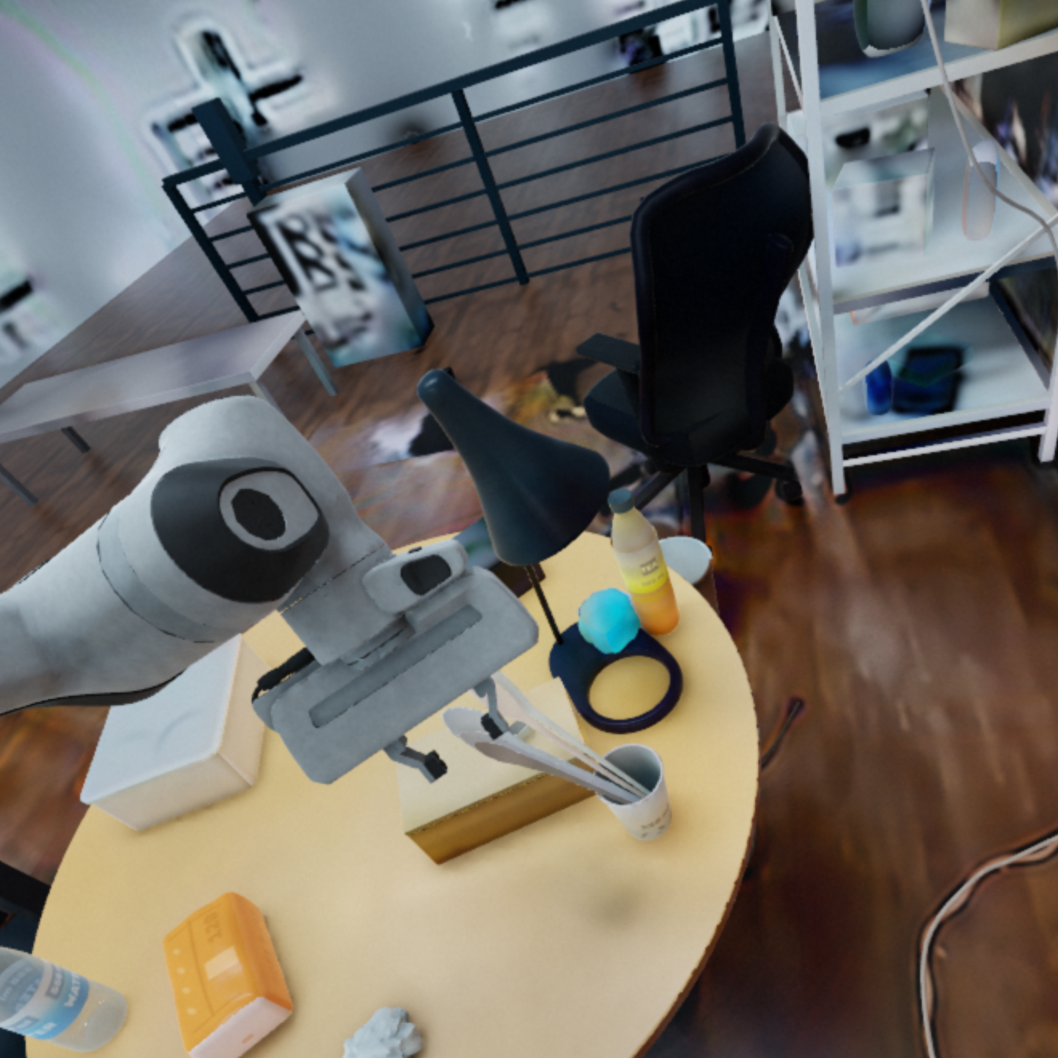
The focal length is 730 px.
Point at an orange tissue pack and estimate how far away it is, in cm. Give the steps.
Location: (234, 935)
Edge pixels: (200, 907), (246, 1051)
Apparent size = sqrt((246 - 200)^2 + (1051 - 907)^2) = 151 px
Real size ≈ 17.0 cm
Depth = focal length * real size / apparent size = 730 * 17.0 / 151 = 82.2 cm
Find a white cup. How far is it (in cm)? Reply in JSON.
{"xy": [642, 770], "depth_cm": 83.3}
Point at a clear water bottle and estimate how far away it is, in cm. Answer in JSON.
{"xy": [29, 1007], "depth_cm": 75.7}
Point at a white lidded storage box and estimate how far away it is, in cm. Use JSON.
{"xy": [180, 797], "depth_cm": 103.0}
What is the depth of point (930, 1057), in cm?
124.0
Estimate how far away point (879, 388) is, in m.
2.06
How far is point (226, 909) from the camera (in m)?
0.84
